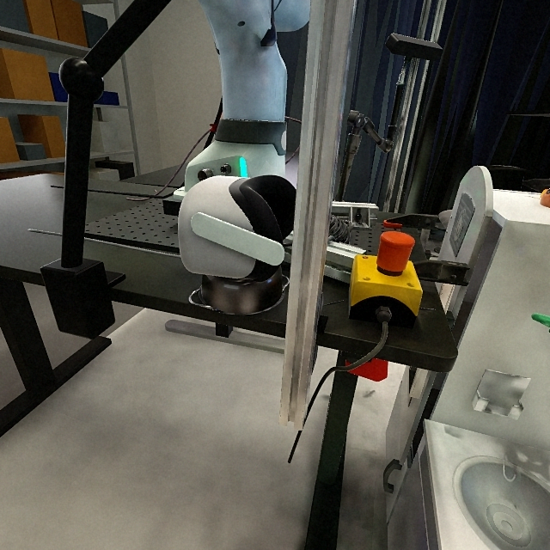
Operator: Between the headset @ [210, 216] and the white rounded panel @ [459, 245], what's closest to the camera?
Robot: The headset
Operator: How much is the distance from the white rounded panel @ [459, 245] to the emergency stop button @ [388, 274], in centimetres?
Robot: 23.5 cm
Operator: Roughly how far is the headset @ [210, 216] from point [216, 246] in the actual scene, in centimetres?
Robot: 3.1 cm
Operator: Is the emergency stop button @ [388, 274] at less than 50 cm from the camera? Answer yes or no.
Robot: Yes
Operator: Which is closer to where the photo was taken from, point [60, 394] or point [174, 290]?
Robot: Point [174, 290]
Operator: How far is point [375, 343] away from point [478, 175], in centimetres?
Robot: 35.1 cm
